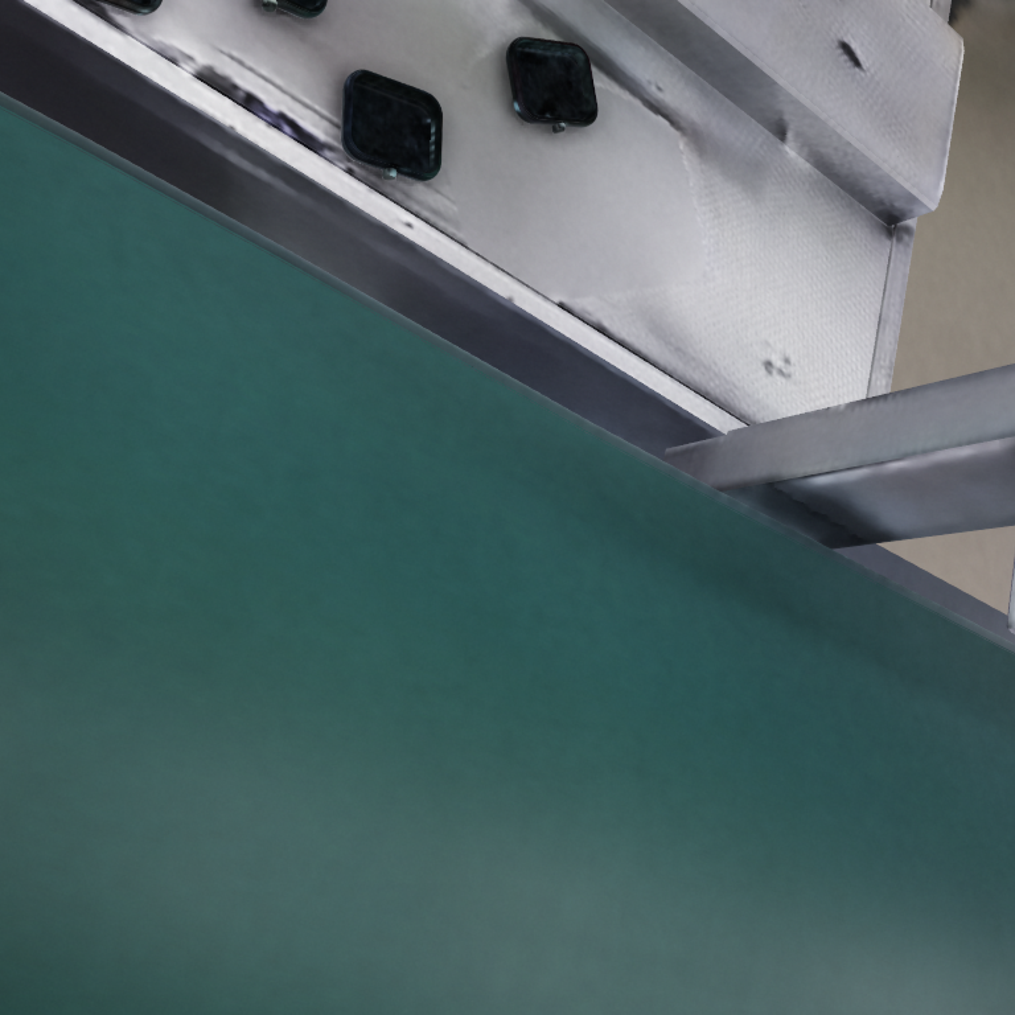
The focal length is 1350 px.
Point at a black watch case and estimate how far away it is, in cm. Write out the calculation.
Pixel: (537, 64)
Endpoints: (544, 38), (560, 133)
Size in pixels = sqrt((560 - 544)^2 + (133 - 38)^2) = 96 px
Physical size ≈ 4.2 cm
Depth = focal length * physical size / size in pixels = 1350 * 4.2 / 96 = 59.1 cm
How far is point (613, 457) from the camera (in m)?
0.54
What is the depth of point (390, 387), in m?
0.49
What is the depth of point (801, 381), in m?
0.67
